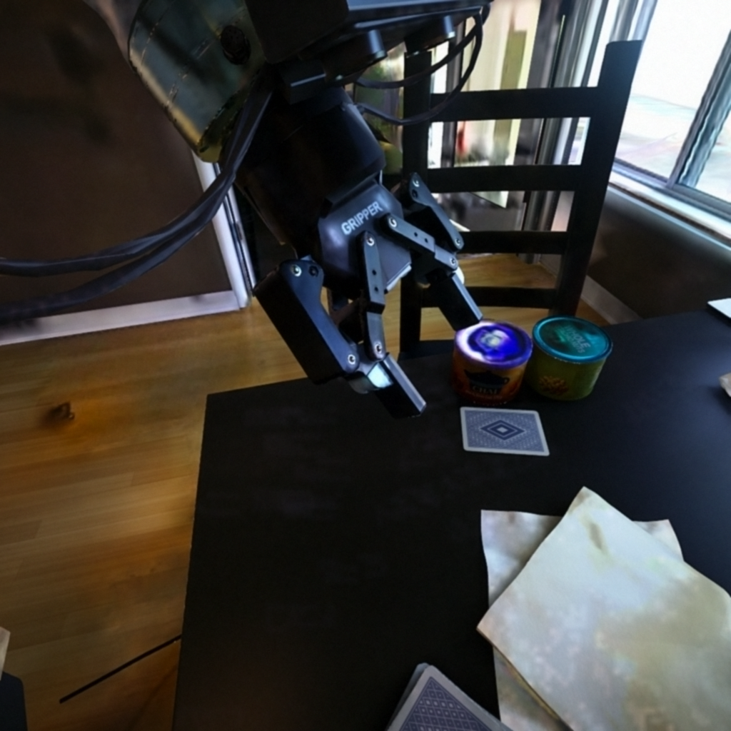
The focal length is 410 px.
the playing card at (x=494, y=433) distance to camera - 18 inches
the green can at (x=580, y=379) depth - 18 inches
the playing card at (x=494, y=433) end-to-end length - 3 inches
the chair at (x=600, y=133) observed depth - 31 inches
